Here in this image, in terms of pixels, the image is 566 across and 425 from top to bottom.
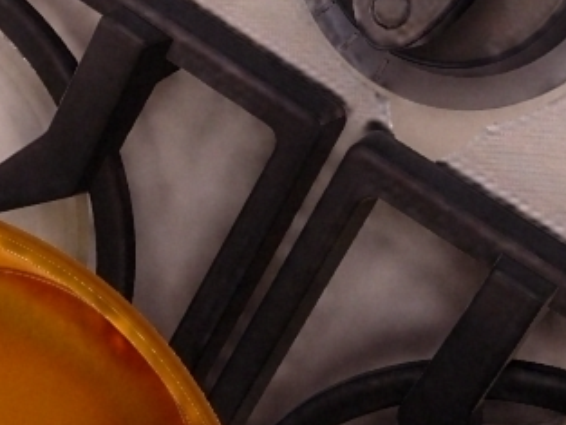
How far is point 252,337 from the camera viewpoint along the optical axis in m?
0.256

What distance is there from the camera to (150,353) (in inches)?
6.30

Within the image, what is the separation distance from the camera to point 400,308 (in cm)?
25.7

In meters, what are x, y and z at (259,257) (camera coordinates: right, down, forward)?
(-0.004, 0.008, 0.256)

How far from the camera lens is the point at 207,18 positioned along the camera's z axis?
25.8 cm

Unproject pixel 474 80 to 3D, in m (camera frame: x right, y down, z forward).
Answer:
(0.031, -0.021, 0.242)

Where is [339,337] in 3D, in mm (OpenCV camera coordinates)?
(10, 22, 262)

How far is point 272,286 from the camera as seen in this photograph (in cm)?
25.4

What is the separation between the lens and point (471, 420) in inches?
9.32

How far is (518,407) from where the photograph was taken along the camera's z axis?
252mm

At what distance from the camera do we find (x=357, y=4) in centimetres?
22.7

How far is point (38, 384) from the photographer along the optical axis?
0.193 metres
